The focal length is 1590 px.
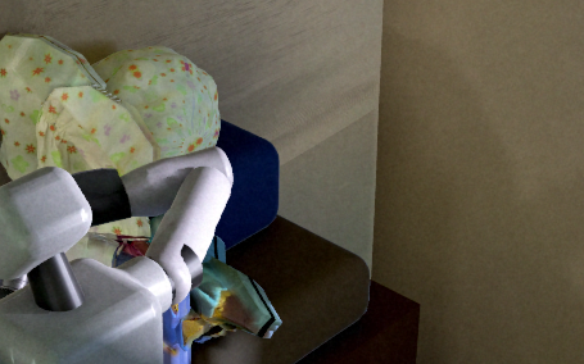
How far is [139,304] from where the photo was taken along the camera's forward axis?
7.850 ft

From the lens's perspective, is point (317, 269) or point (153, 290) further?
point (317, 269)

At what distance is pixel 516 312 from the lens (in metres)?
4.002

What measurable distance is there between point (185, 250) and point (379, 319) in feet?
2.917

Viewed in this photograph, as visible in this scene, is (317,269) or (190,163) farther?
(317,269)

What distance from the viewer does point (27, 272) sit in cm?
234.4

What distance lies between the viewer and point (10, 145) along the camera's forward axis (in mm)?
3035

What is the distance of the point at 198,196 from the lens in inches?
105.53

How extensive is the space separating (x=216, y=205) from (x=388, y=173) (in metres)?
1.479

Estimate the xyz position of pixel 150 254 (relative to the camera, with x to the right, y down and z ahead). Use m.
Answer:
(-0.226, 0.116, 2.551)

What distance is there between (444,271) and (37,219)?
2.014 m

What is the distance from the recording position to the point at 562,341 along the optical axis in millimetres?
3934

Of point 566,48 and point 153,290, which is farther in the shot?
point 566,48

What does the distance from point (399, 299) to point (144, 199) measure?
2.847ft

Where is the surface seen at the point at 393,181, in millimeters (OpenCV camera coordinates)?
(263, -2, 4123)

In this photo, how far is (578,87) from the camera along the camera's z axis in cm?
360.1

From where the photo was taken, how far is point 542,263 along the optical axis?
3.880 meters
